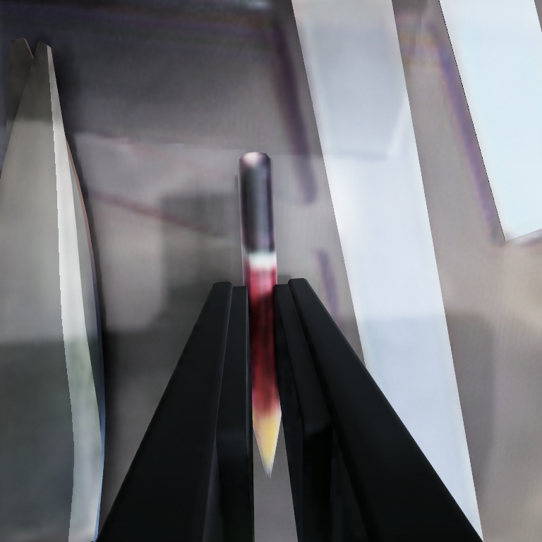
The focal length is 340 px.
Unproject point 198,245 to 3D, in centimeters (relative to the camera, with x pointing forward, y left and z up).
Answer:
(8.7, 1.9, 0.7)

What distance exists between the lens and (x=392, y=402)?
3.63 inches

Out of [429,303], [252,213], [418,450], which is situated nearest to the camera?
[418,450]

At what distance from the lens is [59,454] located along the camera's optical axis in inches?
3.25

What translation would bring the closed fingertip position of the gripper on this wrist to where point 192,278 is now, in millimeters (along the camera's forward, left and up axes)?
(12, 18, 11)

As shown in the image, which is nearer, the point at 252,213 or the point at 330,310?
the point at 252,213

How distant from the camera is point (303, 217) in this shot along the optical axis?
8.8 centimetres

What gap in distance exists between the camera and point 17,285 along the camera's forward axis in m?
0.078

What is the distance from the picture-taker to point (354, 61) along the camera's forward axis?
82 mm

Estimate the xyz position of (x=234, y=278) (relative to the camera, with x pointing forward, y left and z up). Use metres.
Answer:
(0.088, 0.010, -0.002)

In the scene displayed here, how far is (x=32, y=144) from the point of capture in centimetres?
7.6

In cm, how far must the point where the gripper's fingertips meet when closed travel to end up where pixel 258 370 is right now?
0.9

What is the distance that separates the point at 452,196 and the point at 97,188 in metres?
0.091

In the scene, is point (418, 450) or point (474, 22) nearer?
point (418, 450)

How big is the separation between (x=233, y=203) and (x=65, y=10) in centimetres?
5.9

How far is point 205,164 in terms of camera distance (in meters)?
0.085

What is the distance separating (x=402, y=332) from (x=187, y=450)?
7.3 cm

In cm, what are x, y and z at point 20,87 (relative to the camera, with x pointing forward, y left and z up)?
(7.6, 5.6, 4.1)

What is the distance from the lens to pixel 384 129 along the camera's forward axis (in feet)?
0.276

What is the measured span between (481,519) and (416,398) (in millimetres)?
46

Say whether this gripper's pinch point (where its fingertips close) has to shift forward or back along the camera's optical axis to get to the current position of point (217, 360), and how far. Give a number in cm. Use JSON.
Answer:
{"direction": "back", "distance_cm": 3.2}

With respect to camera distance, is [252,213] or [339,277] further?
[339,277]

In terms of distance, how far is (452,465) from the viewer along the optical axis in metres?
0.095

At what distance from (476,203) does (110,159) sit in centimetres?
9.5

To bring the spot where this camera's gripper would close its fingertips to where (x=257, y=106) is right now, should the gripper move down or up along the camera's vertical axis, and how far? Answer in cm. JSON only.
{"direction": "up", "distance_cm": 5.4}

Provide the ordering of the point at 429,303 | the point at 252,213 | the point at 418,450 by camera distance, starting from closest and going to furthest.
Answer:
the point at 418,450 → the point at 252,213 → the point at 429,303

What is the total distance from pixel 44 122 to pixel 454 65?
0.099m
